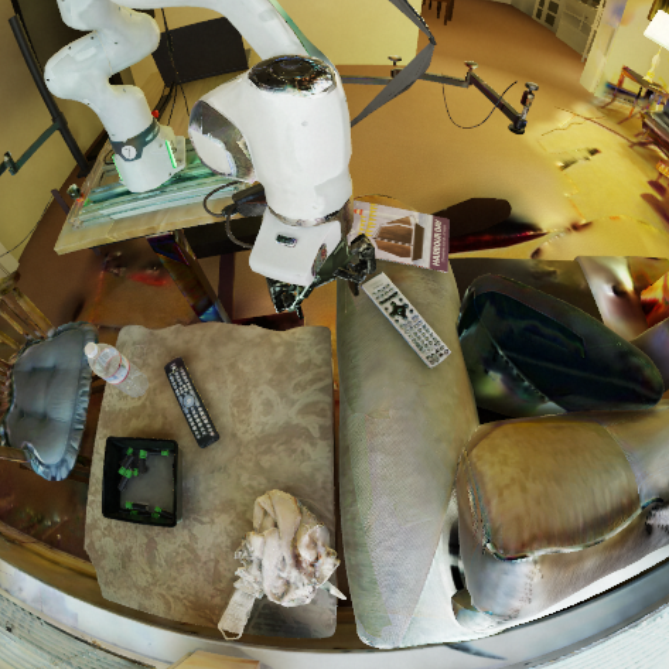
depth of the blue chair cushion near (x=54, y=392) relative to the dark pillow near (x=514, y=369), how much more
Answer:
20.3 centimeters
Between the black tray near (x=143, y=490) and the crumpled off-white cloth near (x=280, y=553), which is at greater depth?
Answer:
the black tray
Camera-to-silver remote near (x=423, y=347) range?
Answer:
58.0 centimeters
